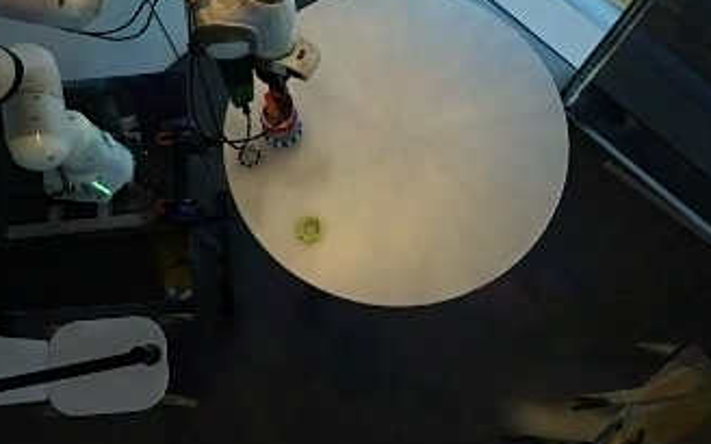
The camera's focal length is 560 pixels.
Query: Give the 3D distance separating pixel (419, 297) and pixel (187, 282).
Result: I get 58 centimetres.
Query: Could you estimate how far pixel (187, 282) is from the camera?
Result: Approximately 136 centimetres.
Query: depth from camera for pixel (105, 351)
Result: I'd say 194 centimetres.
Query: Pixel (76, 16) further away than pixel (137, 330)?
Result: no
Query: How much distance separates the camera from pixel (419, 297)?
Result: About 140 centimetres from the camera.
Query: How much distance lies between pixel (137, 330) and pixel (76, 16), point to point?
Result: The distance is about 143 centimetres.
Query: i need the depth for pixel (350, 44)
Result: The depth is 157 centimetres.
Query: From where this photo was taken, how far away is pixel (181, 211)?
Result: 135 centimetres, roughly.
